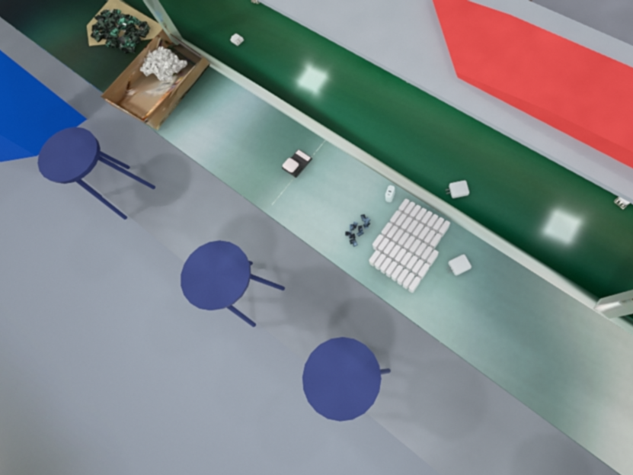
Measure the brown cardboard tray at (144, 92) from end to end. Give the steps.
Physical span ≈ 39.8 cm
Opposite edges: (128, 114), (185, 43)
Span in the image = √((185 - 128)² + (114 - 43)²) = 91 px
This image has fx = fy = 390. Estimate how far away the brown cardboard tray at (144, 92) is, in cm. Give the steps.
Depth = focal length · physical span / span in the image = 390 · 39.8 / 91 = 170.6 cm
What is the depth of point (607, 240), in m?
1.30
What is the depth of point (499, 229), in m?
1.35
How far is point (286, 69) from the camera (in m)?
1.64
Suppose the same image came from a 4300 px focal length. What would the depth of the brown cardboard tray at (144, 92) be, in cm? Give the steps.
Depth = focal length · physical span / span in the image = 4300 · 39.8 / 91 = 1880.7 cm
